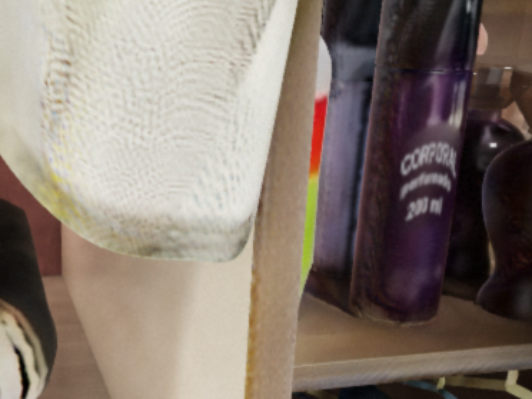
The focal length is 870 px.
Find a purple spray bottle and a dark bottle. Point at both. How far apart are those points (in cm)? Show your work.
Purple spray bottle: pixel (393, 262), depth ~ 46.6 cm
Dark bottle: pixel (529, 250), depth ~ 47.7 cm
Difference across the image ~ 7.7 cm
Depth difference = 47.7 - 46.6 = 1.1 cm
Distance = sqrt(difference across the image**2 + depth difference**2) = sqrt(7.7**2 + 1.1**2) = 7.8 cm
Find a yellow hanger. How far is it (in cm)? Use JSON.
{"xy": [506, 386], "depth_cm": 61.6}
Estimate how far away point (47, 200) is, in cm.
20.5
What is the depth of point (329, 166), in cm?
53.0
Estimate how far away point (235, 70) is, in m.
0.21
